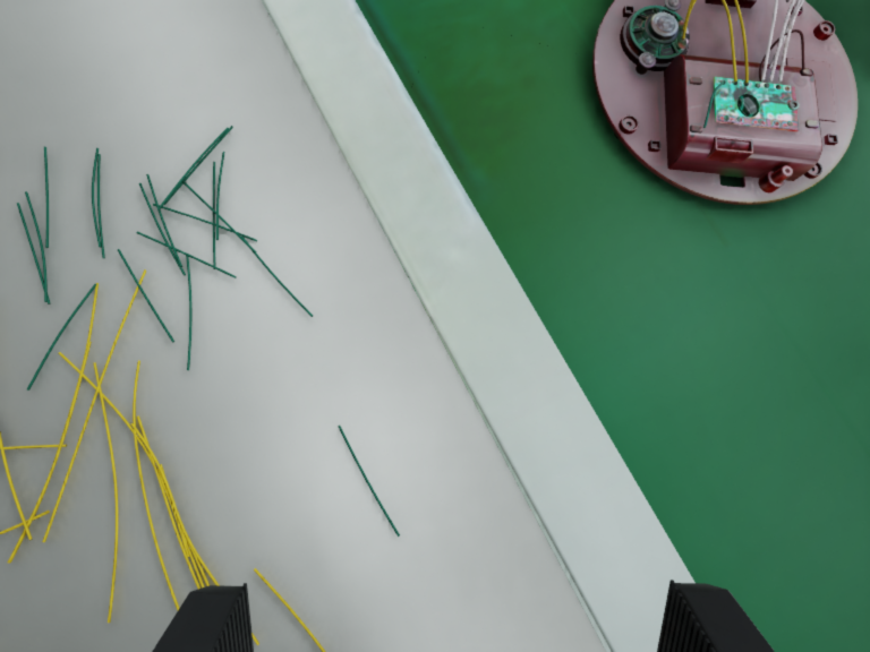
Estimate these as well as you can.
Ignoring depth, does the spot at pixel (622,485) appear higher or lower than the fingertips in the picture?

Higher

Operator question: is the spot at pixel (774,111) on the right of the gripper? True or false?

True

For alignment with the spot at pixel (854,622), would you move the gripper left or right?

Right

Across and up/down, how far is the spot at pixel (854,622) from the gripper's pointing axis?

Right 0.149 m / down 0.081 m

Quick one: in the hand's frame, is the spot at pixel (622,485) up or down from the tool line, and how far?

Down 0.035 m

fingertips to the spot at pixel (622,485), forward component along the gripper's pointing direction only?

About 0.090 m

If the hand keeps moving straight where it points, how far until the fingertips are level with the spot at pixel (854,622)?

About 0.074 m

